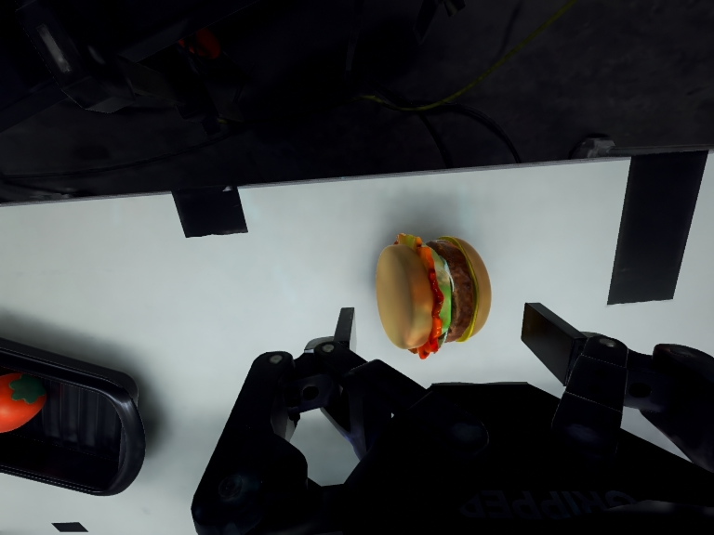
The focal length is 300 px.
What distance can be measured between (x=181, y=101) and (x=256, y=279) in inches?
5.70

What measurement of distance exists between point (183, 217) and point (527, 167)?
25.1 centimetres

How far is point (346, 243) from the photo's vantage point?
0.753 ft

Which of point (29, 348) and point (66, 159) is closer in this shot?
point (29, 348)

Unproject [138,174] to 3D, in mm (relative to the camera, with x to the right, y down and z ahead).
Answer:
(-706, -301, 967)

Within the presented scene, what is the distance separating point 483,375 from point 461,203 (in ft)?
0.511

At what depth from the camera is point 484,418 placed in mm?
81

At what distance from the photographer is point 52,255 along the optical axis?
0.242 metres

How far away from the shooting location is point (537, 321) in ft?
0.456

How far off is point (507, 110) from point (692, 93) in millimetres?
504

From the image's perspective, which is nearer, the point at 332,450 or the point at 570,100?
the point at 332,450

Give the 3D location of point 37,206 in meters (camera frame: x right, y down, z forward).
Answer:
(-0.243, -0.046, 0.228)

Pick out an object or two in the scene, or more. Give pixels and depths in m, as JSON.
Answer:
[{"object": "toy hamburger", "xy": [423, 297], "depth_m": 0.160}]

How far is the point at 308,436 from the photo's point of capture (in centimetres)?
29.9

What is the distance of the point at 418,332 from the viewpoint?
164 mm

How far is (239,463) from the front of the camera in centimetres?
6.7

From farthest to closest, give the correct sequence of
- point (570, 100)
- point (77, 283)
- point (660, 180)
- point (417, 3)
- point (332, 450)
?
point (570, 100) > point (417, 3) > point (332, 450) > point (77, 283) > point (660, 180)

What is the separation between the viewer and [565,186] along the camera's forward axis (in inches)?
8.25
